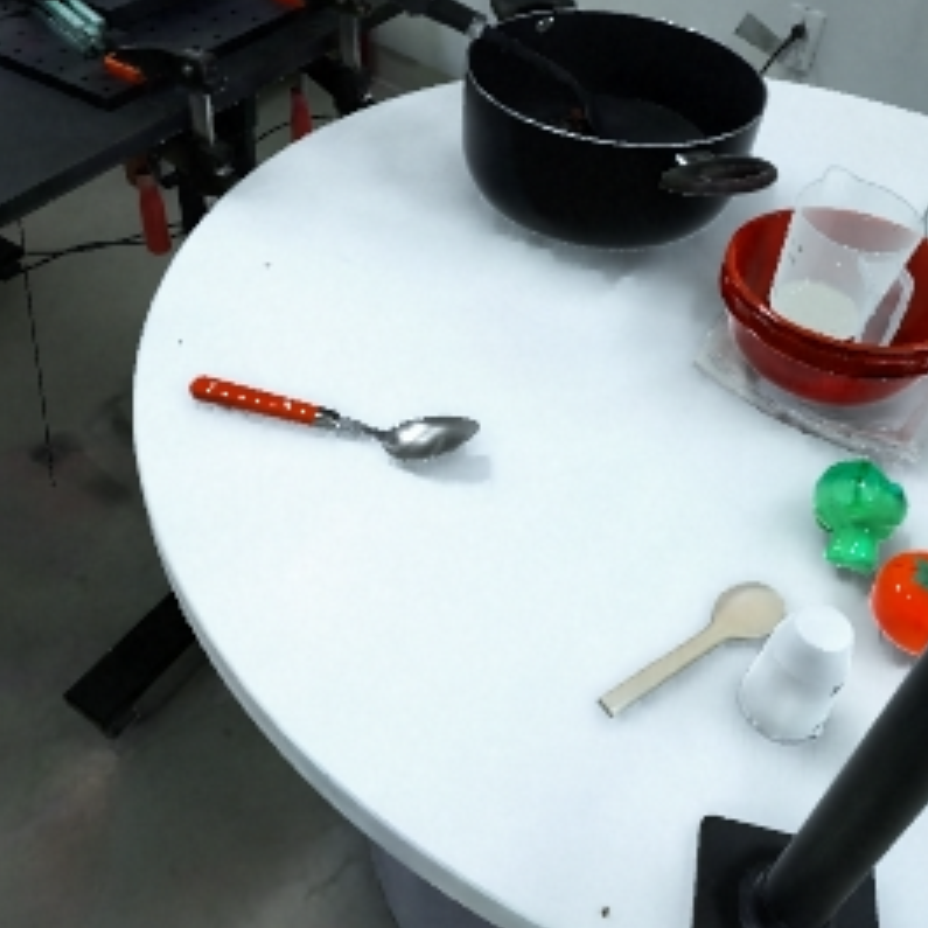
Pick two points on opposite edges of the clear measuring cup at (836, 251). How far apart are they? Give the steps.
True size ≈ 7.8 cm
Endpoints: (785, 238), (906, 271)
Size in the image = √((906 - 785)² + (271 - 238)²) = 125 px
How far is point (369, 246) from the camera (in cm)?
78.8
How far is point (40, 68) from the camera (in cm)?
81.1
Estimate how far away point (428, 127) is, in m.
0.94
